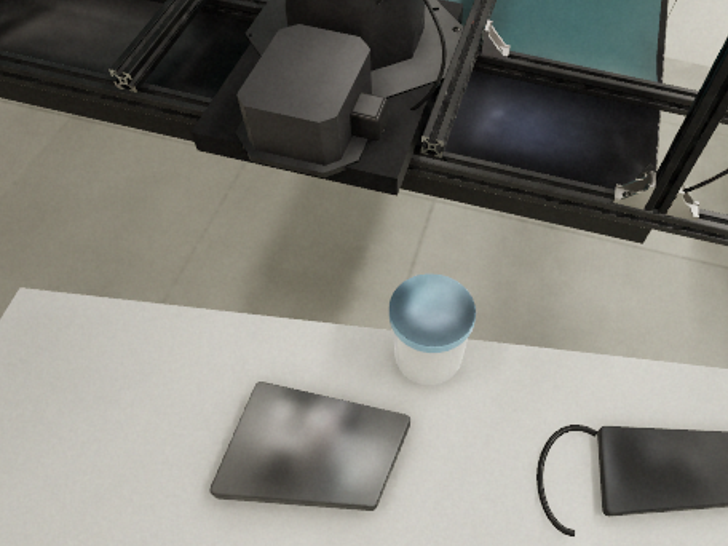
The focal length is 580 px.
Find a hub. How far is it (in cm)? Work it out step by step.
Pixel: (677, 460)
Opposite edges: (688, 429), (695, 509)
Span in the image = √((695 − 688)² + (509 − 429)²) = 80 px
Actual span ≈ 5.9 cm
Depth = focal length × actual span / span in the image = 580 × 5.9 / 80 = 42.8 cm
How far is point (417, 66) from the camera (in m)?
0.566
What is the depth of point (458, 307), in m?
0.412
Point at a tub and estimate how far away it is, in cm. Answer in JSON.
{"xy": [427, 332], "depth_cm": 40.0}
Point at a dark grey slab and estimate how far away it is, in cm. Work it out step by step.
Pixel: (262, 465)
Opposite edges: (231, 438), (390, 474)
Span in the image = √((390 − 231)² + (474 − 438)²) = 163 px
Actual span ≈ 11.4 cm
Depth = focal length × actual span / span in the image = 580 × 11.4 / 163 = 40.6 cm
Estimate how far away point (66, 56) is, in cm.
59.5
